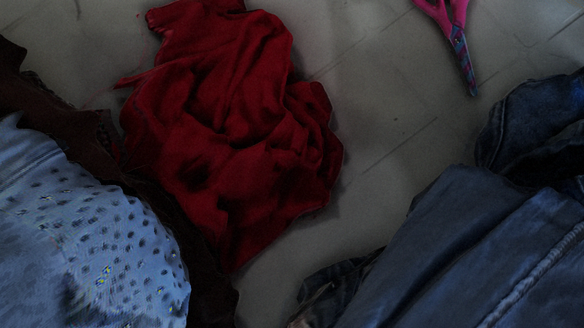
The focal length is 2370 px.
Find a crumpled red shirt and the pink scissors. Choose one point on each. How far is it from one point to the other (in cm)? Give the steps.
Crumpled red shirt: at (226, 156), depth ≈ 193.1 cm
Pink scissors: at (471, 88), depth ≈ 200.3 cm
Gap in the image plane ≈ 21.2 cm
Depth gap = 200.3 − 193.1 = 7.2 cm
Total distance = √(gap in the image plane² + depth gap²) = √(21.2² + 7.2²) = 22.4 cm
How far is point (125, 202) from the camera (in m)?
1.82
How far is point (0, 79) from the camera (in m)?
1.91
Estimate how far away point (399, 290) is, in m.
1.83
